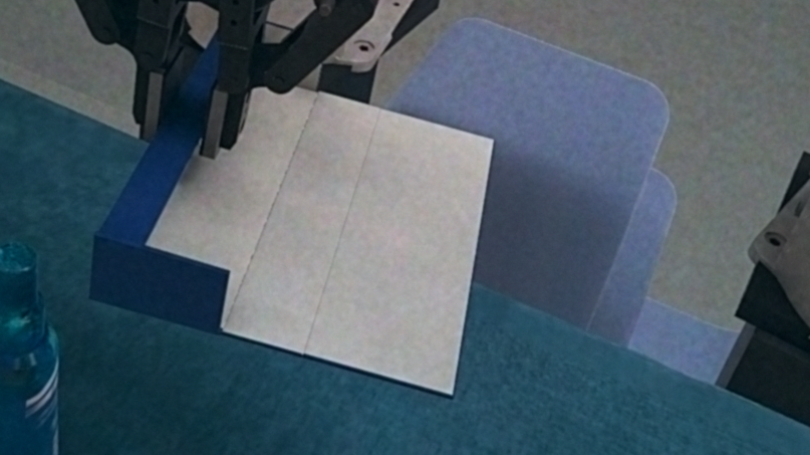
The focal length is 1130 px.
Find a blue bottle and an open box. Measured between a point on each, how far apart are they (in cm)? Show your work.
Blue bottle: at (24, 388), depth ≈ 49.1 cm
Open box: at (336, 265), depth ≈ 45.3 cm
Offset across the image ≈ 15.0 cm
Depth offset = 49.1 - 45.3 = 3.8 cm
Total distance = √(offset across the image² + depth offset²) = √(15.0² + 3.8²) = 15.5 cm
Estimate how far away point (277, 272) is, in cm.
44.3
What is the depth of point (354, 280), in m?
0.45
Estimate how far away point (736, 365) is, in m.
0.77
